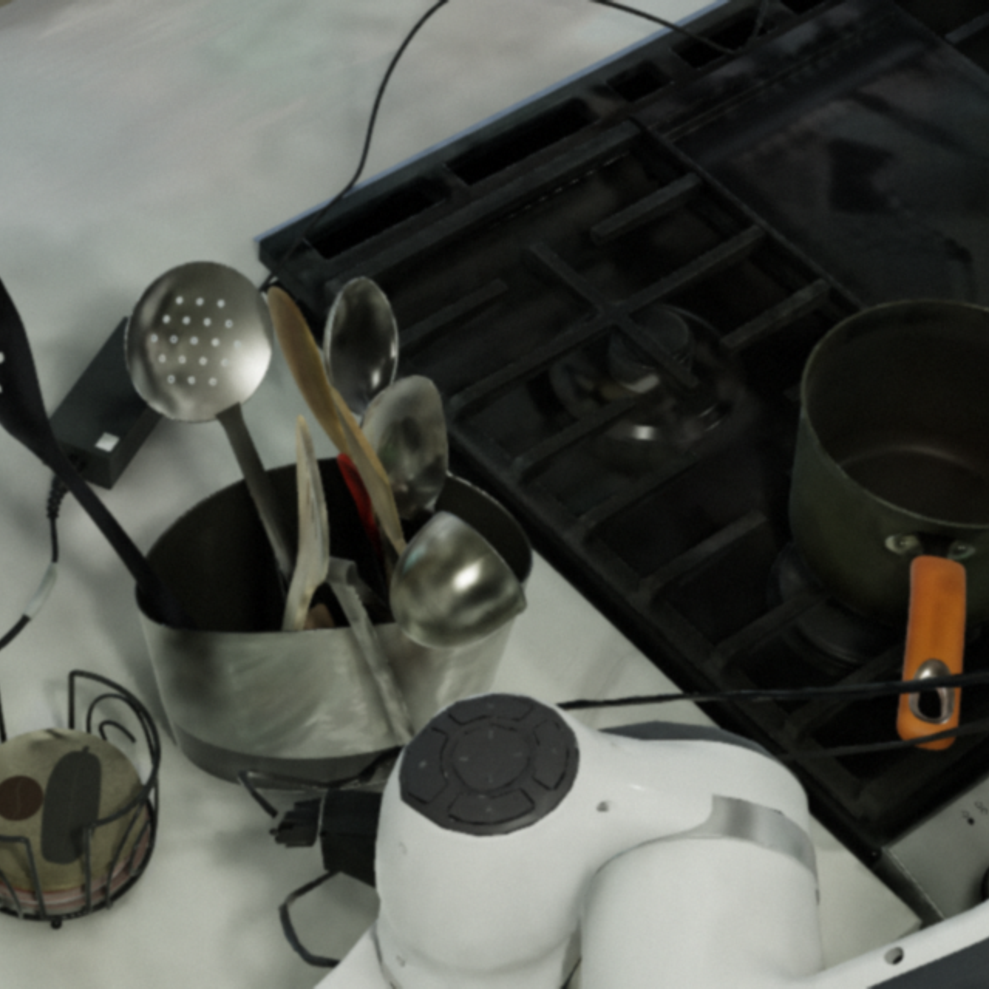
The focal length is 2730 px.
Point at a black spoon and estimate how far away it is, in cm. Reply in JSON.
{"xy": [17, 419], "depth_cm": 136.6}
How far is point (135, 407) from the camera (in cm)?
165.5
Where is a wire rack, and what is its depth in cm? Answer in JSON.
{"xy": [142, 866], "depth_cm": 146.8}
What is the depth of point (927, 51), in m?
1.89
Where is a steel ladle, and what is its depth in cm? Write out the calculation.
Position in the image: (441, 561)
Edges: (407, 545), (490, 636)
Size in the image = √((490 - 407)² + (636 - 545)²) = 123 px
Real size ≈ 5.9 cm
Distance from the camera = focal length · real size / size in the image = 2730 · 5.9 / 123 = 131.0 cm
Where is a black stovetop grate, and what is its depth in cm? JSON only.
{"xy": [498, 461], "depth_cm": 164.6}
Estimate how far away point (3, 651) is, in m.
1.57
